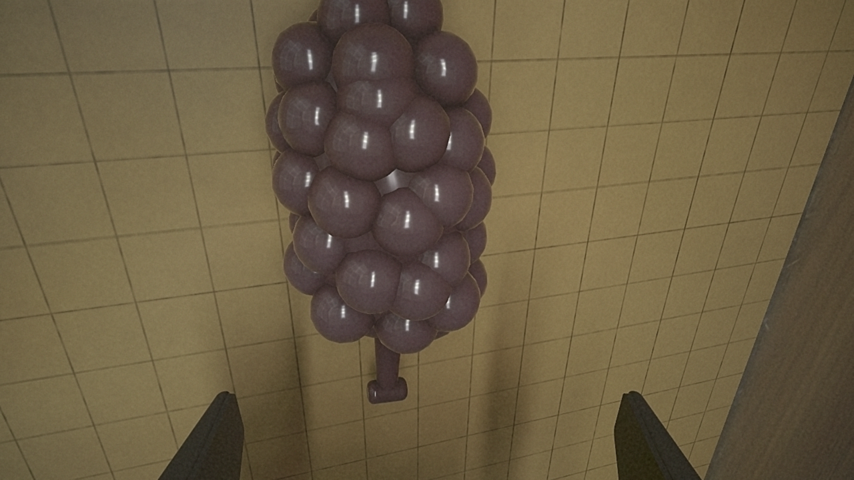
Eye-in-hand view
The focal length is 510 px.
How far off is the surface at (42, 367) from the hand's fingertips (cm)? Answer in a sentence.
The gap from the gripper tips to the surface at (42, 367) is around 15.5 cm.

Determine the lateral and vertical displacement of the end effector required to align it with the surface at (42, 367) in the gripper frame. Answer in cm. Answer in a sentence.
To line the gripper up with the surface at (42, 367) in its own frame, it should move 13.4 cm left and 4.7 cm down.

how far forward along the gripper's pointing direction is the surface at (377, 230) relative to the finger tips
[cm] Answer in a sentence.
Only counting the approach direction, the surface at (377, 230) is forward of the fingertip plane by 4.6 cm.

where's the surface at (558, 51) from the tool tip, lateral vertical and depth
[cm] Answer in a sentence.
For the jaws to reach the surface at (558, 51), they need to travel 4.6 cm right, 4.7 cm up and 12.0 cm forward.

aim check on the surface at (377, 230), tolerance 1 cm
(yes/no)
no

